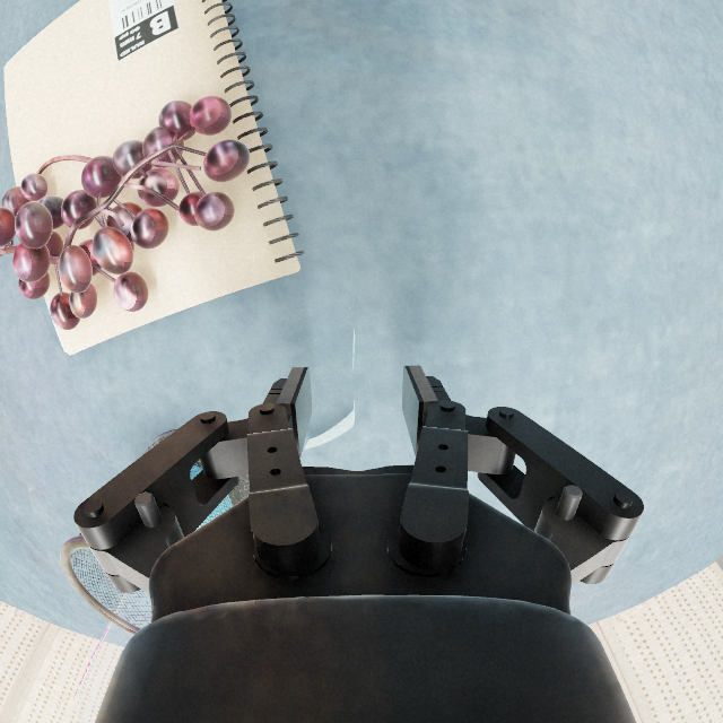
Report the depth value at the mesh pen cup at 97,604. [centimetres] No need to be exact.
Depth: 13 cm.
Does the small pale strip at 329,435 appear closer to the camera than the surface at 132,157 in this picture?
no
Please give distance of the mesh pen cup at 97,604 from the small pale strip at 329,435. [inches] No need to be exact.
6 in
